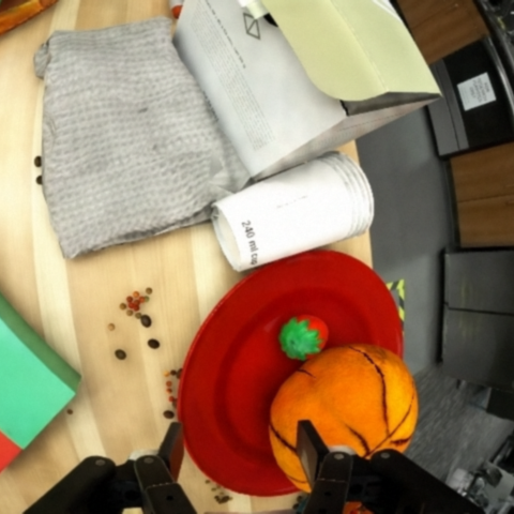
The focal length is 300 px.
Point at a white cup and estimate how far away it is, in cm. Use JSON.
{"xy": [322, 211], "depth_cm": 21.1}
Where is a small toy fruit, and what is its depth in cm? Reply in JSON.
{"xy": [304, 335], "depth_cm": 23.6}
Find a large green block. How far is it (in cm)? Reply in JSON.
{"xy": [27, 358], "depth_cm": 16.9}
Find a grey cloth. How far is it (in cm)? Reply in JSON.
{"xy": [112, 112], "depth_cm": 20.0}
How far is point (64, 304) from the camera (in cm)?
21.3
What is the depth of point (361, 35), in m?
0.10
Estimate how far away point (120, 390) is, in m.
0.22
